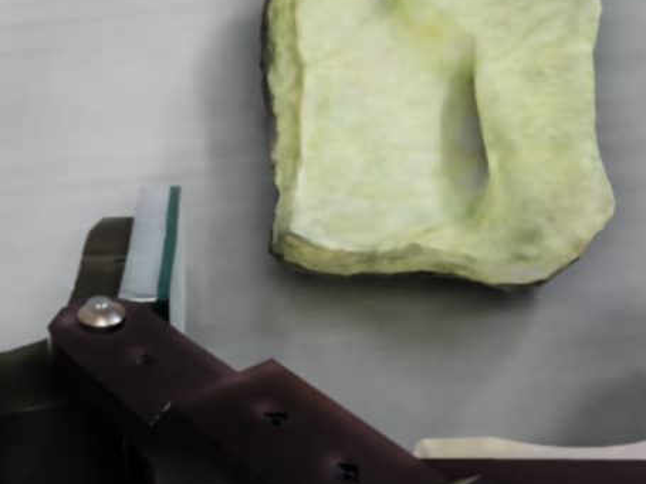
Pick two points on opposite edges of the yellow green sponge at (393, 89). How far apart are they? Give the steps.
Actual size ≈ 5.2 cm
Endpoints: (262, 96), (594, 80)
Size in the image = √((594 − 262)² + (96 − 80)²) = 332 px
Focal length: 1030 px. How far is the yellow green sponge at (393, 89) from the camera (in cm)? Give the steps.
Distance = focal length × actual size ÷ size in the image = 1030 × 5.2 ÷ 332 = 16.1 cm
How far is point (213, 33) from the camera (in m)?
0.19
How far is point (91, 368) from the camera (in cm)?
10.8
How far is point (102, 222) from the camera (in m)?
0.15
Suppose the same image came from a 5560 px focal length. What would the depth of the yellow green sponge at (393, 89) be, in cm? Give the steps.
Distance = focal length × actual size ÷ size in the image = 5560 × 5.2 ÷ 332 = 87.1 cm
